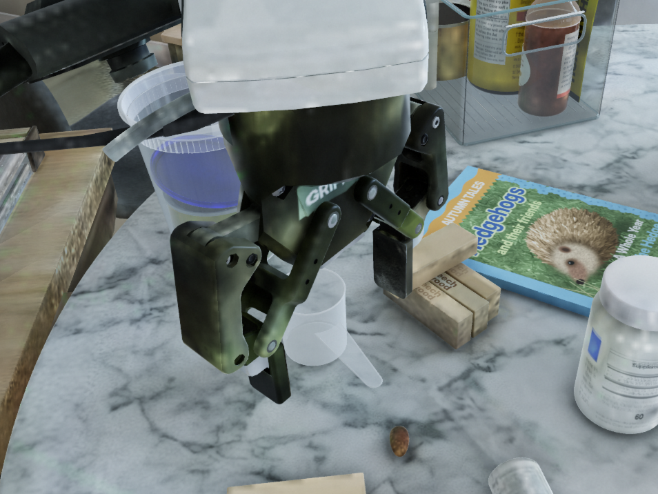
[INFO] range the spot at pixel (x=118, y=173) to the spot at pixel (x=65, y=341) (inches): 31
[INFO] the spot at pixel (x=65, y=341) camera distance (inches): 20
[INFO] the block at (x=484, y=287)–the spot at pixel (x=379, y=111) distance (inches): 10
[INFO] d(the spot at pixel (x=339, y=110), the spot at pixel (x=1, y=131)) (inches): 25
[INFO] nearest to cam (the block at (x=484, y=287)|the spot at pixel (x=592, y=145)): block at (x=484, y=287)
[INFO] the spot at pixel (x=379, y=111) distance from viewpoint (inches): 10
